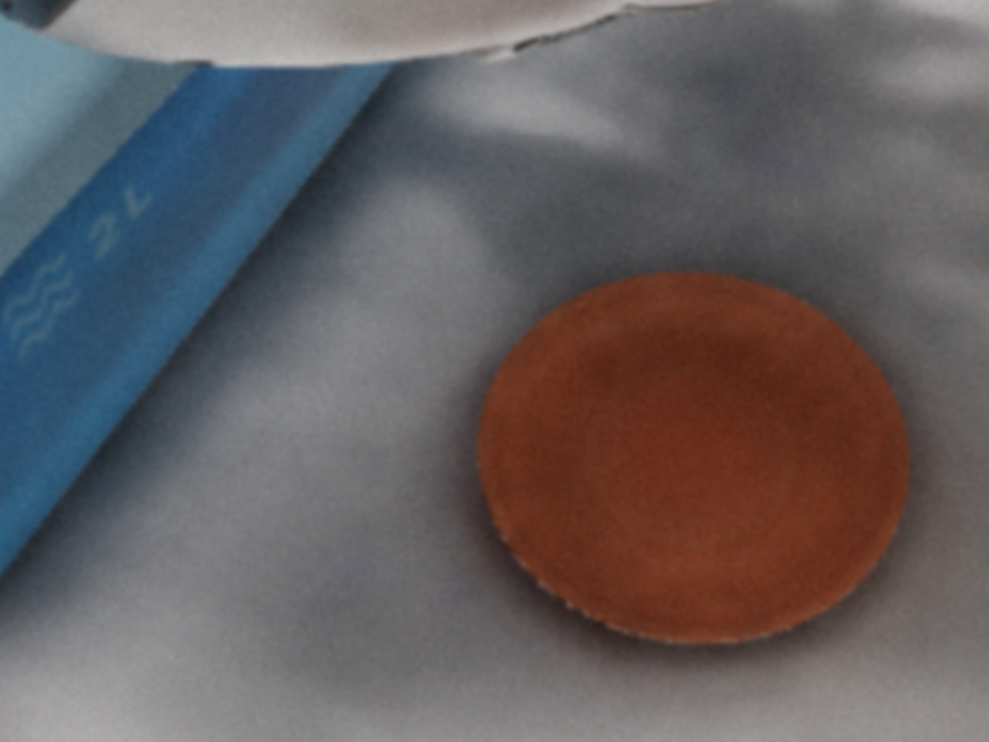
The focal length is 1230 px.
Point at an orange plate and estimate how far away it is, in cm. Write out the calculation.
Position in the image: (689, 407)
Opposite edges: (476, 457), (908, 457)
Size in the image = 908 - 476 = 432 px
Actual size ~ 9.9 cm
Depth = focal length * actual size / size in the image = 1230 * 9.9 / 432 = 28.2 cm
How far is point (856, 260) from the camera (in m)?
0.325
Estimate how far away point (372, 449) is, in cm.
29.2
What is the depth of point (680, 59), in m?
0.366
